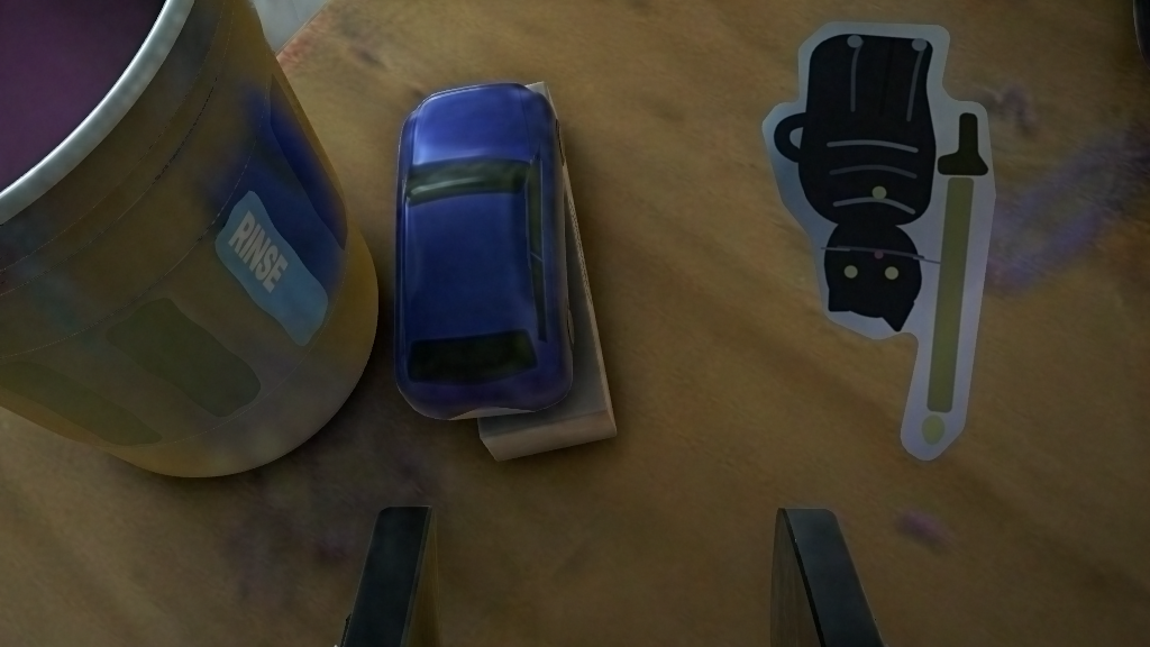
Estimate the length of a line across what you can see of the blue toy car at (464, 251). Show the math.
Real size ≈ 3.2 cm
Opposite edges: (395, 251), (565, 251)
Apparent size = 565 − 395 = 170 px
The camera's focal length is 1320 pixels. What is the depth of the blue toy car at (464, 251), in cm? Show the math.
Distance from the camera = focal length × real size ÷ apparent size = 1320 × 3.2 ÷ 170 = 24.8 cm
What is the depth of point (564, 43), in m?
0.296
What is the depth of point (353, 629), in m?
0.134
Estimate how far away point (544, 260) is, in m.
0.240
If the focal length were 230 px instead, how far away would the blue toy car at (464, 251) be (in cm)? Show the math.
Distance from the camera = focal length × real size ÷ apparent size = 230 × 3.2 ÷ 170 = 4.3 cm
